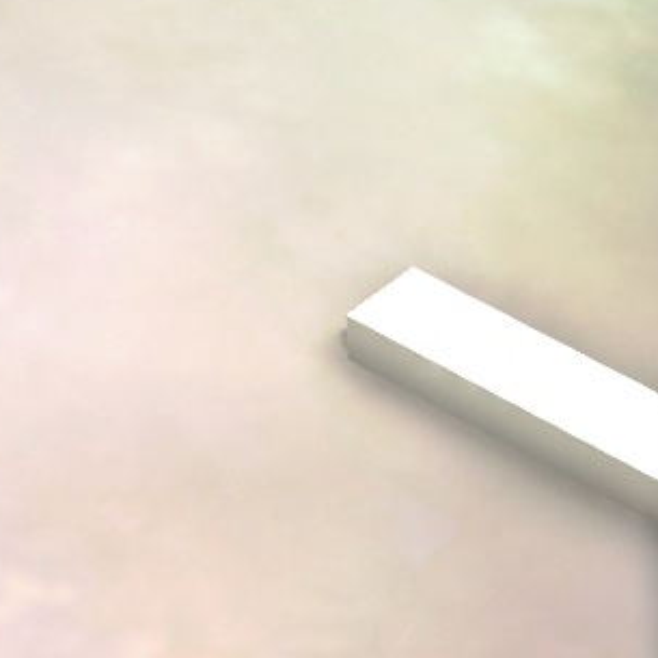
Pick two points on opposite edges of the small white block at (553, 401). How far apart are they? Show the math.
Actual size ≈ 1.9 cm
Opposite edges: (525, 455), (580, 351)
Size in the image = √((580 - 525)² + (455 - 351)²) = 118 px
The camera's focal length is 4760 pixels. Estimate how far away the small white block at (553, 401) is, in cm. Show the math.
Depth = focal length · actual size / size in the image = 4760 · 1.9 / 118 = 76.6 cm
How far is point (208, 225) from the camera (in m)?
0.784
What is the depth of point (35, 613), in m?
0.709
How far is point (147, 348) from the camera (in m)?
0.759
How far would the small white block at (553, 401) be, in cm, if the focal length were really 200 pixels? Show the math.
Depth = focal length · actual size / size in the image = 200 · 1.9 / 118 = 3.2 cm
